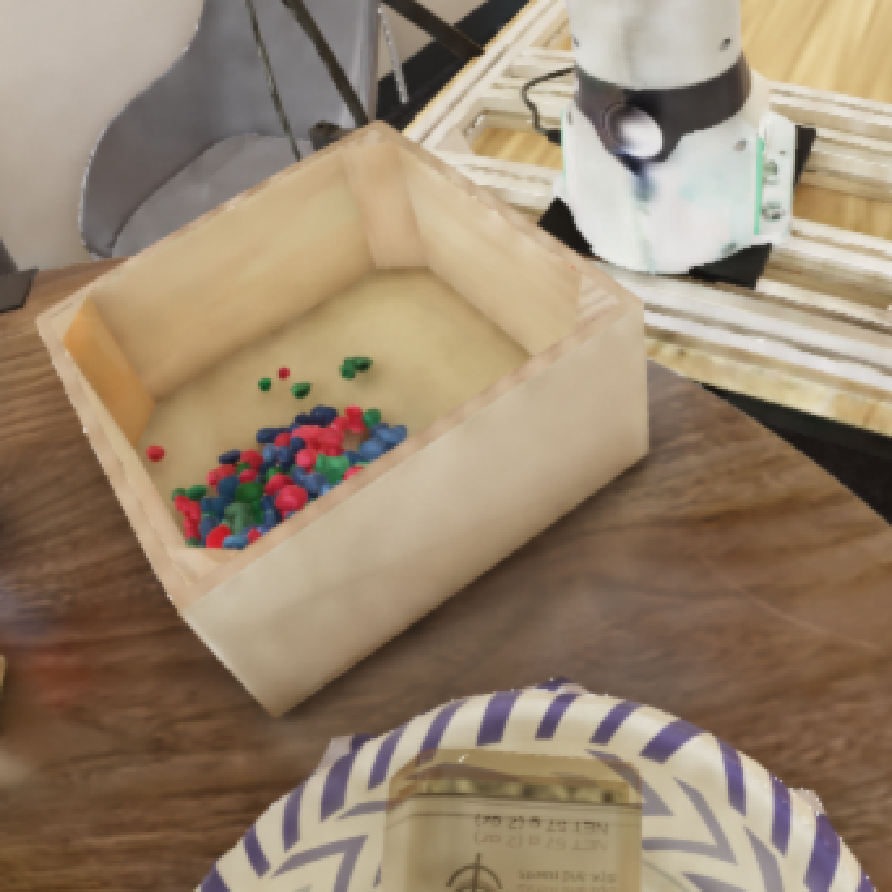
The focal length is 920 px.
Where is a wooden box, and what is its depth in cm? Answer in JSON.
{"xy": [522, 395], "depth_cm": 21.7}
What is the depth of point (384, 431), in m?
0.272
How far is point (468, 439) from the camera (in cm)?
21.4
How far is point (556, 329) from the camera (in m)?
0.267
